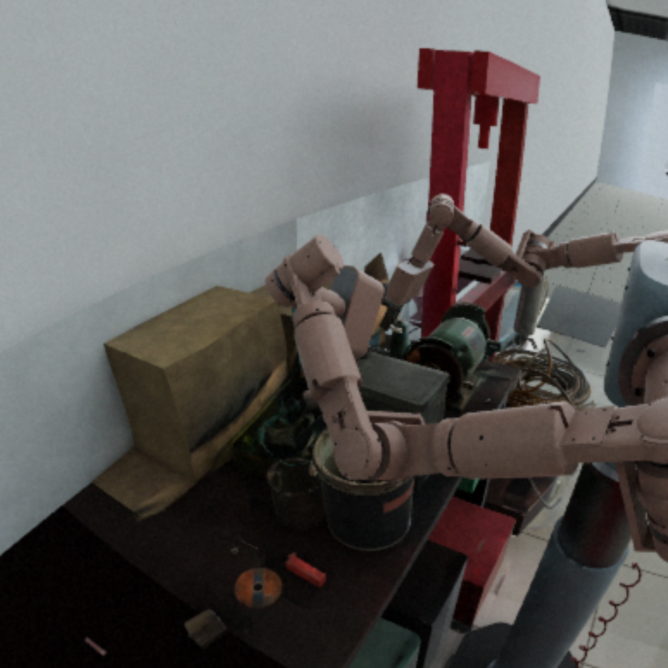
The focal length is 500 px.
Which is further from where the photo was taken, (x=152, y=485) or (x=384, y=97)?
(x=384, y=97)

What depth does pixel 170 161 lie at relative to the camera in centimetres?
108.3

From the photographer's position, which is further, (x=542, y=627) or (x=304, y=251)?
(x=542, y=627)

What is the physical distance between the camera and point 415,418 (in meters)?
0.66

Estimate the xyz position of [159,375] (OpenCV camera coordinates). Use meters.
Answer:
(-0.352, 0.077, 0.960)

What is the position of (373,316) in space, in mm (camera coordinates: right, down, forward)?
(71, -31, 892)

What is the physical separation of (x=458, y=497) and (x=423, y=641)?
718mm

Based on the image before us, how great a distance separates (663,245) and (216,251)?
1048 millimetres

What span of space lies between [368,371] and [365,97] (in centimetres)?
114.4

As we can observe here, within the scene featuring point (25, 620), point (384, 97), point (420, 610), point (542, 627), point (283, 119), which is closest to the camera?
point (25, 620)

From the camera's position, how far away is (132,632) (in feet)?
2.39

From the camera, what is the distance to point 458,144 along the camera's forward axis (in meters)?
1.40

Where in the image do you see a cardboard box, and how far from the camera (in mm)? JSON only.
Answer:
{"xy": [225, 366], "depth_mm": 1071}

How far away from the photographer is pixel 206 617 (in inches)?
29.61

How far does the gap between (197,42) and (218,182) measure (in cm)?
36.8

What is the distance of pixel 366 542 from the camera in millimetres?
886

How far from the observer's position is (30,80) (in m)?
0.73

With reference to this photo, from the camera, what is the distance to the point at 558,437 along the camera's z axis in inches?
16.30

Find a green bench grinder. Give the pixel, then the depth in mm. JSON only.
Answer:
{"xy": [463, 344], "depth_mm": 1249}
